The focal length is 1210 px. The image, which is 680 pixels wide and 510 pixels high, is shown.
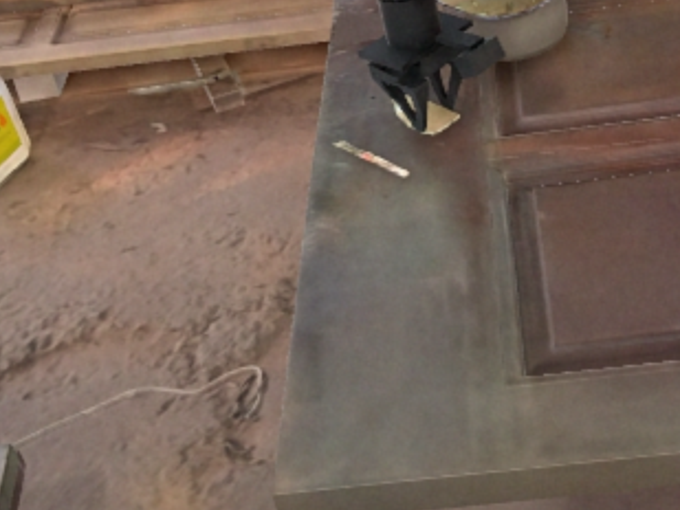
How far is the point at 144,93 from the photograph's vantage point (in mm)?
2936

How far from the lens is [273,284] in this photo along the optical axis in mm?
2302

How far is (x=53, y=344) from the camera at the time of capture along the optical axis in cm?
230.4

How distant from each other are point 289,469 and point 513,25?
2.010ft

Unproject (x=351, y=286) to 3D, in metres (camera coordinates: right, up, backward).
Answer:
(0.011, -0.029, -1.107)

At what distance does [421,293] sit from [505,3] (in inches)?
20.12

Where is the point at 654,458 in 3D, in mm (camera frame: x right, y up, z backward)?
(235, -152, -894)

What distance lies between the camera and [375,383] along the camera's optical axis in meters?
1.01

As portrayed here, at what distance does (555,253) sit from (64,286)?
1511 mm

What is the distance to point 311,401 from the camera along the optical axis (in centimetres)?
100.5

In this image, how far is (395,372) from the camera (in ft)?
3.32

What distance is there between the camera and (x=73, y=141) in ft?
9.22

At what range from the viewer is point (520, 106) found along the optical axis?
51.02 inches

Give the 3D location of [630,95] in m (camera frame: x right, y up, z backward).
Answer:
(0.312, 0.171, -1.268)

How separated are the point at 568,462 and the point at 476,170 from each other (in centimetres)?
39.1

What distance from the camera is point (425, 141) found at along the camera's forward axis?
1.26 metres

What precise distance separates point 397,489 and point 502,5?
71.6 cm
